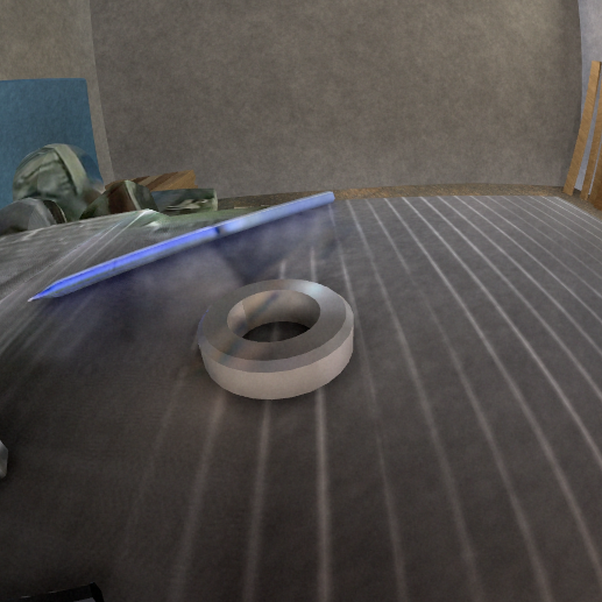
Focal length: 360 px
Relative to the camera, the thin black rod at <76, 596> sits at a depth of 38 millimetres.
The photo places the grey spacer ring at <274, 363> at a depth of 83 millimetres.
The distance from point <312, 374> to the thin black rod at <76, 596> is 70 millimetres.
With point <231, 306> set to zero depth, the blue pencil at <58, 287> sits at 36 millimetres.
The depth of point <259, 323> is 114 millimetres.
The photo places point <117, 268> at a depth of 155 millimetres.
